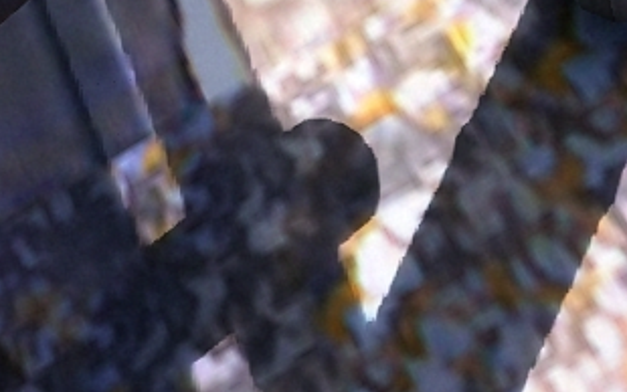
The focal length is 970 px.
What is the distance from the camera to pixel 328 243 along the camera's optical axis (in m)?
0.22

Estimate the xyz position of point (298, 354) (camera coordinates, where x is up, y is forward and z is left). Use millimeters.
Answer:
(-35, 216, 3)

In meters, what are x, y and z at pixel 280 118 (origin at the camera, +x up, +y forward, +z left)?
(0.019, 0.233, 0.008)

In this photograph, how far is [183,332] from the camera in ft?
0.75

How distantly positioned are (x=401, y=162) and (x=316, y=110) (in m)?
0.03

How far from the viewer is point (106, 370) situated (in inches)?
9.18

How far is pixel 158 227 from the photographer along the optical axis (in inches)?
9.35

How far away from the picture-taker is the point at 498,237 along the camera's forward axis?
20.5 cm

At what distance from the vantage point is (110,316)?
23.6cm

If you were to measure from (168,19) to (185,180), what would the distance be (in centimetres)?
4.4

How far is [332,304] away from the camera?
0.22 meters

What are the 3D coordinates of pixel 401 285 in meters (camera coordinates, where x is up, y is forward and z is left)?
(-0.020, 0.211, -0.019)

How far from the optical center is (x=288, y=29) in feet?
0.78

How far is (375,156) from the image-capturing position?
0.22m
